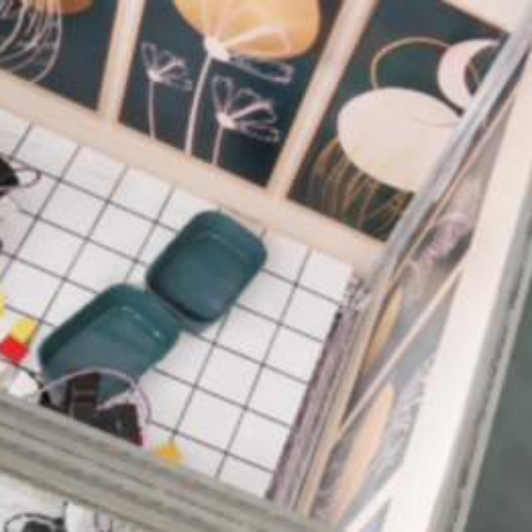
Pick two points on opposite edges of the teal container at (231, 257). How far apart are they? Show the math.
Physical size ≈ 17.0 cm
Edges: (171, 240), (238, 299)
Size in the image = √((238 - 171)² + (299 - 240)²) = 89 px
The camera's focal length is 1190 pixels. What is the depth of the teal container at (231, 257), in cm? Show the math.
Depth = focal length × physical size / size in the image = 1190 × 17.0 / 89 = 227.3 cm
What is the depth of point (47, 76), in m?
2.228
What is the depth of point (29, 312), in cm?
214.5
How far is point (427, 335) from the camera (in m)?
1.648
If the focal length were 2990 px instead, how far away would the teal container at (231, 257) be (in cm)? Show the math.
Depth = focal length × physical size / size in the image = 2990 × 17.0 / 89 = 571.1 cm
